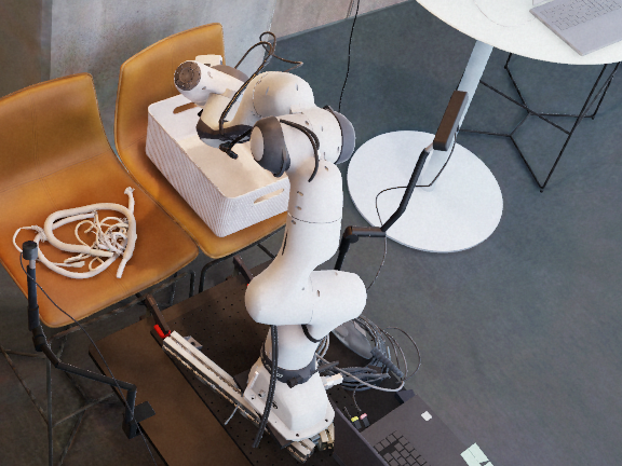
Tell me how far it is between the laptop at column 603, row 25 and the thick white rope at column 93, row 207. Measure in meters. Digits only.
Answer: 1.55
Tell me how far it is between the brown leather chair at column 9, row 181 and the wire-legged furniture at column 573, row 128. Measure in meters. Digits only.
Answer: 2.13
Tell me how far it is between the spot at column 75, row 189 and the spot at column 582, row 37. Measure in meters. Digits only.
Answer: 1.48
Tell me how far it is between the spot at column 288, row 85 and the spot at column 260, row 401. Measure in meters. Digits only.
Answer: 0.73
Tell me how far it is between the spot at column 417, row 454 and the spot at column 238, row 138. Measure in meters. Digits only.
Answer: 0.80
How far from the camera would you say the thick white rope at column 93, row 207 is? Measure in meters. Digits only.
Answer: 2.93
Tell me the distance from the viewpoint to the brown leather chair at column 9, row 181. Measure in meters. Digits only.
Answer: 2.87
